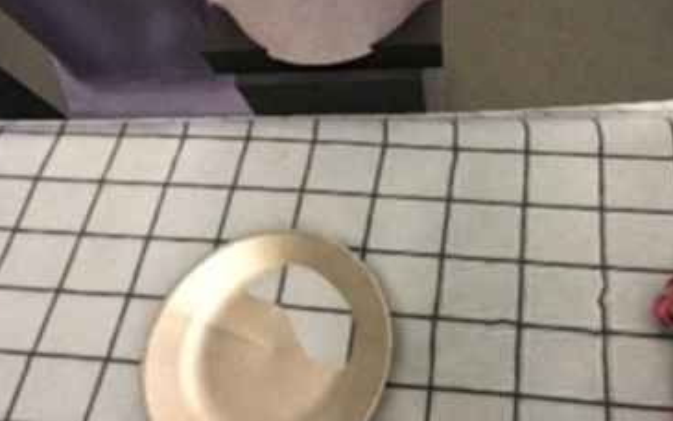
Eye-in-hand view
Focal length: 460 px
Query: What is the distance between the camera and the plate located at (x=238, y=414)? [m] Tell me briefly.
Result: The depth is 0.266 m.
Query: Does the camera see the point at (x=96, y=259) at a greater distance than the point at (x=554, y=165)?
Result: Yes.
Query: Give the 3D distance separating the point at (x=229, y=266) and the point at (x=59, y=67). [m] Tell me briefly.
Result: Looks like 0.457 m.
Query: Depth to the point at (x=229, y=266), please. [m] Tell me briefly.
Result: 0.299 m or so.
